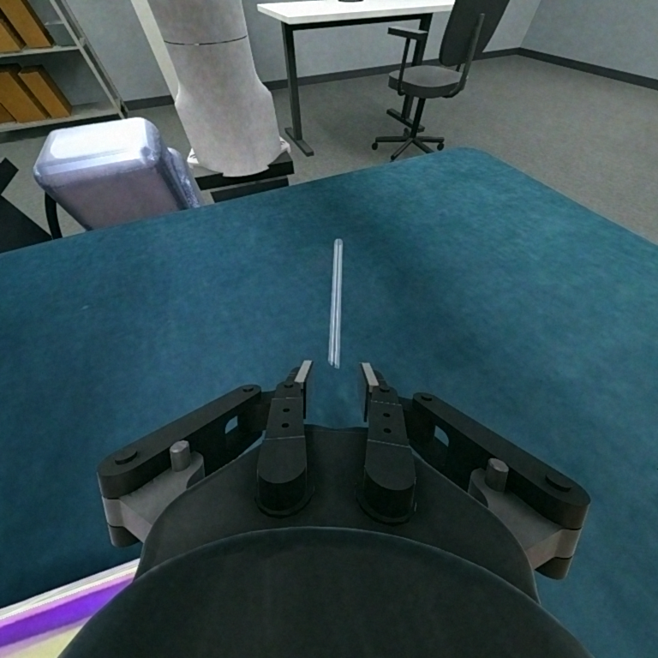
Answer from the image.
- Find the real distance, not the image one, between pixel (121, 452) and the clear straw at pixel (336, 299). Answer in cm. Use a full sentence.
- Going straight from pixel (121, 452) to the clear straw at pixel (336, 299) covers 21.1 cm.
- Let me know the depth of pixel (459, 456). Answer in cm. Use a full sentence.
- From where the picture was taken, pixel (459, 456) is about 8.2 cm away.
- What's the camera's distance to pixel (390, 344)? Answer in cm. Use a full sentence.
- Looking through the camera, pixel (390, 344) is about 23.4 cm away.
